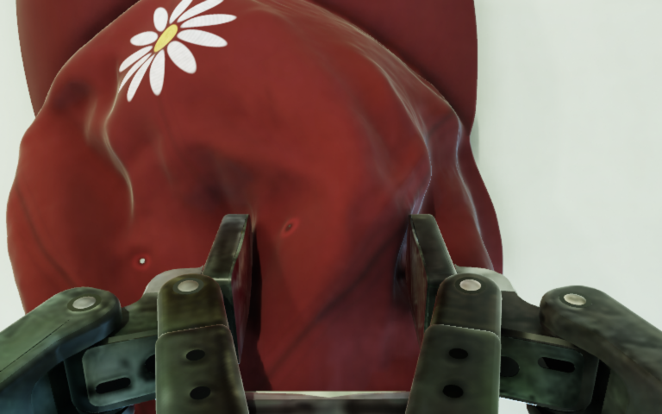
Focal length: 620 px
### Distance from camera: which is greater, the spot at pixel (507, 123) or the spot at pixel (489, 283)? Answer in a sentence.
The spot at pixel (507, 123) lies farther out.

### the depth at the spot at pixel (198, 339)? Answer in a sentence.
Its depth is about 9.6 cm.

### quick q: the spot at pixel (345, 159) farther from cam than the spot at pixel (570, 56)? Yes or no?
No

### please estimate depth for the spot at pixel (552, 384)
Answer in a sentence.
The camera is 11.7 cm from the spot at pixel (552, 384).

